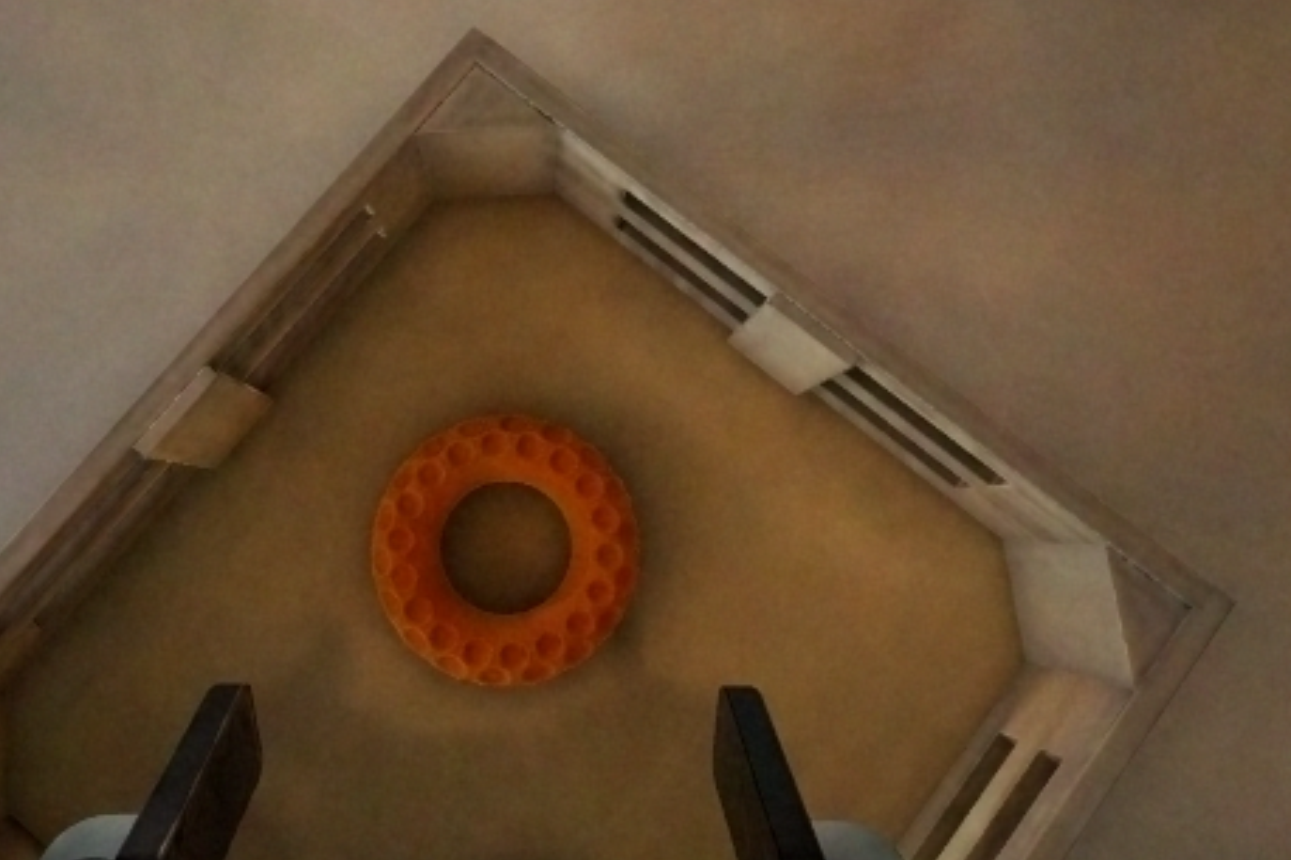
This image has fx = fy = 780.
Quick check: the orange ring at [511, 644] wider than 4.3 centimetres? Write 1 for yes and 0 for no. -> 1
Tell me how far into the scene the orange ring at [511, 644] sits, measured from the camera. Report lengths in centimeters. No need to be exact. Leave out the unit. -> 25
